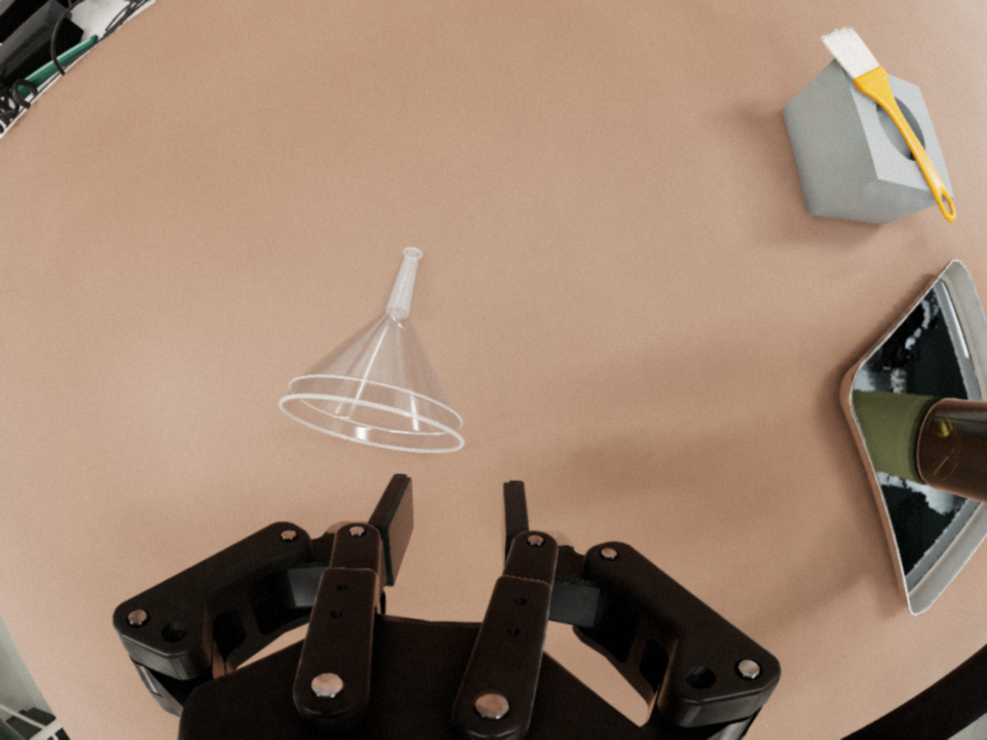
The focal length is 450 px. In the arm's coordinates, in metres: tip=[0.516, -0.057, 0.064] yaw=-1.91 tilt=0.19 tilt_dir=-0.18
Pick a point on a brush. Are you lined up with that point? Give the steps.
Brush: at (872, 85)
Going straight down, the gripper lands at: (479, 447)
Gap right in the picture ≈ 0.243 m
Gap up in the picture ≈ 0.239 m
Picture right, in the arm's axes = (cos(yaw), sin(yaw)) = (cos(-1.91), sin(-1.91)) = (-0.333, -0.943)
Picture up, in the arm's axes = (-sin(yaw), cos(yaw)) = (0.943, -0.333)
Move = gap right × picture right + gap up × picture up = 0.243 × (-0.333, -0.943) + 0.239 × (0.943, -0.333) = (0.144, -0.309) m
New position = tip + move = (0.516, -0.057) + (0.144, -0.309) = (0.660, -0.366) m
Length of the move = √(0.144² + (-0.309)²) = 0.341 m
Lined up (within 0.02 m)? 0.341 ≥ 0.02, so no
